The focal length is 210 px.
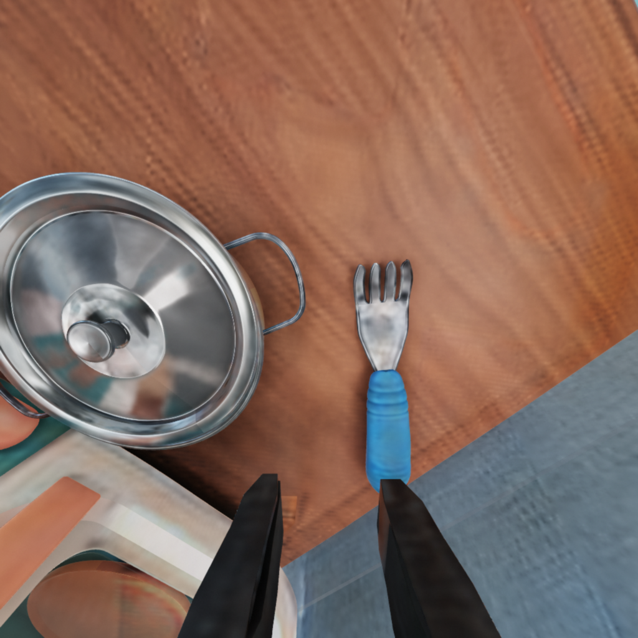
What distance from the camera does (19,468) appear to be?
0.281 feet

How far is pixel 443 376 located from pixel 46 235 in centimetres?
17.4

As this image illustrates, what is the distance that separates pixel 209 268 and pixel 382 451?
0.115 metres

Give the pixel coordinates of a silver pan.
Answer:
(262, 236)

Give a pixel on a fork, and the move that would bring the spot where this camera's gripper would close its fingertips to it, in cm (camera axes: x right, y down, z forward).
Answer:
(382, 319), offset (2.7, -6.9, 2.3)

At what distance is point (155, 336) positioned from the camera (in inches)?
2.93

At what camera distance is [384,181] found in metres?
0.092

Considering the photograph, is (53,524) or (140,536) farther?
(140,536)

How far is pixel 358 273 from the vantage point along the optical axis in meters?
0.097

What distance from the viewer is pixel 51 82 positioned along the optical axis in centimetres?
8.3

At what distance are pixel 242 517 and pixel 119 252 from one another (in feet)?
0.301

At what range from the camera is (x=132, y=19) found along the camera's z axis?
3.08 inches

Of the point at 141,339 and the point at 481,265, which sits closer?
the point at 141,339

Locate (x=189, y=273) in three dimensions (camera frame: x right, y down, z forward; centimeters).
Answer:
(-4.4, -1.6, 7.2)

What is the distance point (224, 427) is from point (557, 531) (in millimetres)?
219

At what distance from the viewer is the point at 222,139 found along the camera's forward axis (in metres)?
0.088

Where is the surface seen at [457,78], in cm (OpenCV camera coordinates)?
(5.4, -9.3, 8.3)

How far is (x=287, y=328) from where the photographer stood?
10.9 cm
